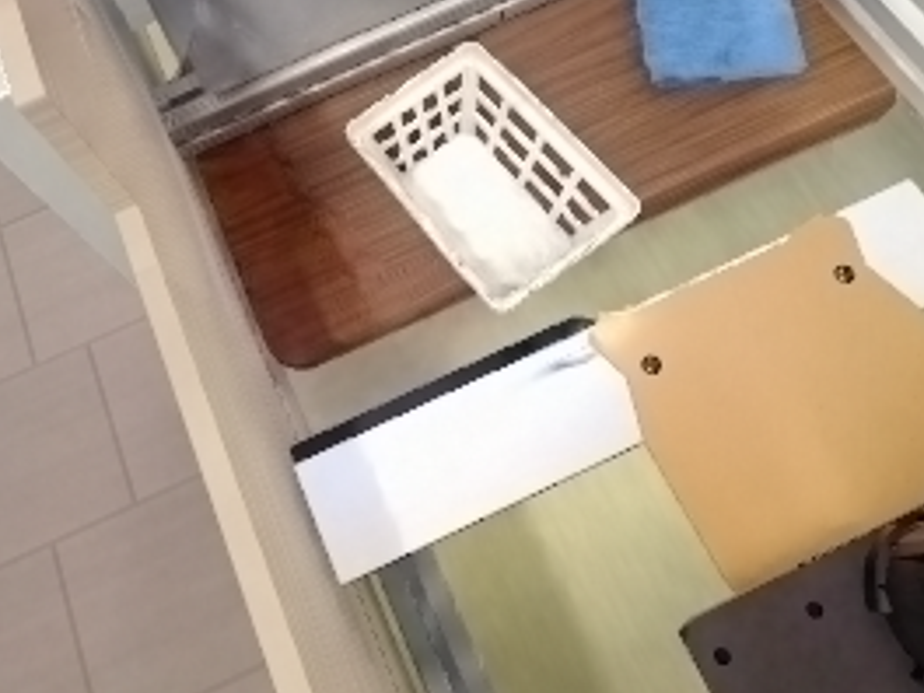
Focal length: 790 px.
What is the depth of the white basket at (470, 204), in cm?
47.8
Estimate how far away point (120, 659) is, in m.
1.225
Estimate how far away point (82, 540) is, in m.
1.301
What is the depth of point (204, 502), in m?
1.304
